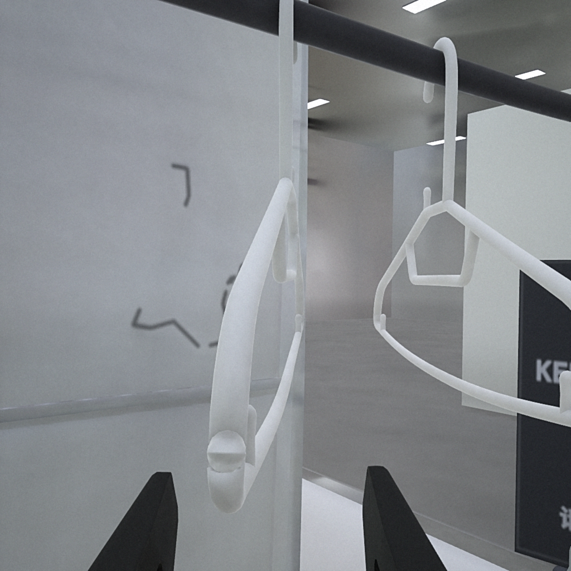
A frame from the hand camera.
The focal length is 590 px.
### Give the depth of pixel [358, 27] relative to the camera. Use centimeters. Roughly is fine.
31 centimeters

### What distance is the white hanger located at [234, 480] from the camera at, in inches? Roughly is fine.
4 inches

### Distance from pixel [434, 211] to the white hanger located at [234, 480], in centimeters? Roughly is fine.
29 centimeters

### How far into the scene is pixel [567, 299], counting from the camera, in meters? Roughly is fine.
0.20 meters

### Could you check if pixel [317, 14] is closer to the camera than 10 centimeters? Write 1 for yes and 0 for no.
0

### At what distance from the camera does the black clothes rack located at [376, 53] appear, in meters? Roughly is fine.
0.32 meters

